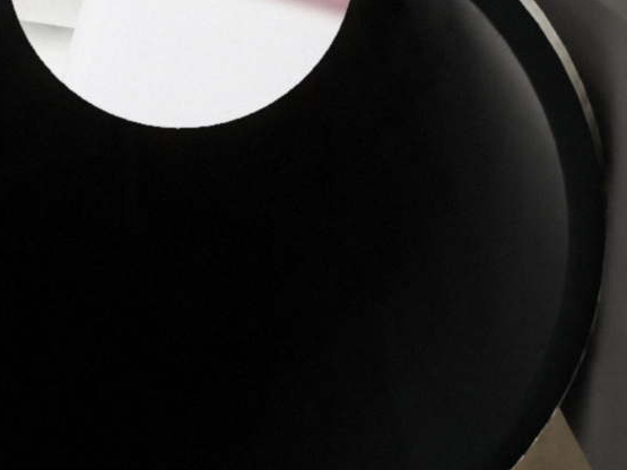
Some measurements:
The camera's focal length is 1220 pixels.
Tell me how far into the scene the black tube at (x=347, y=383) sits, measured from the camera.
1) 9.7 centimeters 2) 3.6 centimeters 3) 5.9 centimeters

1)

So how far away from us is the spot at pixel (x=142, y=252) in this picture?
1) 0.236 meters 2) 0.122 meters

2)

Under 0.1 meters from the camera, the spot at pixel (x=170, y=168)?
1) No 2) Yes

1)

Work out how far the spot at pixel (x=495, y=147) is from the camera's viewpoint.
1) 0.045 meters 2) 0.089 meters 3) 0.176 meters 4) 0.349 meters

2)

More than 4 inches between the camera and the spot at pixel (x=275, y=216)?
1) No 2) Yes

2)

